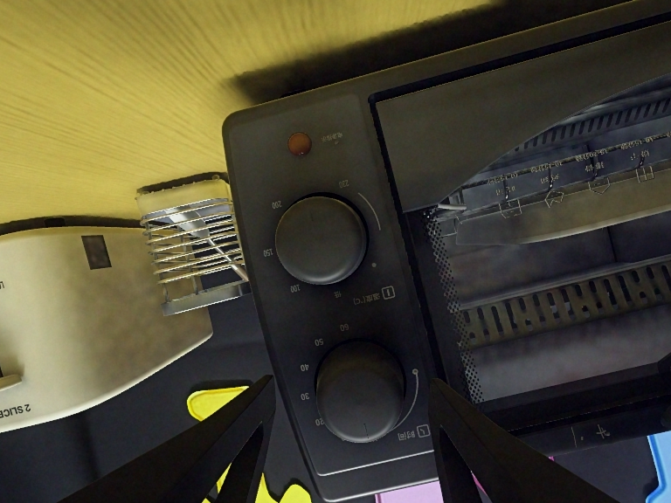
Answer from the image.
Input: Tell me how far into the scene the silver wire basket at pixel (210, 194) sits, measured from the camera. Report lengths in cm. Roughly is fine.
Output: The estimated depth of the silver wire basket at pixel (210, 194) from the camera is 27 cm.
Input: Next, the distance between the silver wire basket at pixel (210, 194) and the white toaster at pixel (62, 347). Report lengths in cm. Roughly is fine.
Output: distance from the silver wire basket at pixel (210, 194) to the white toaster at pixel (62, 347) is roughly 17 cm
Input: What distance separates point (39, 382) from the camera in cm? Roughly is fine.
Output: In camera coordinates, point (39, 382) has a depth of 27 cm.
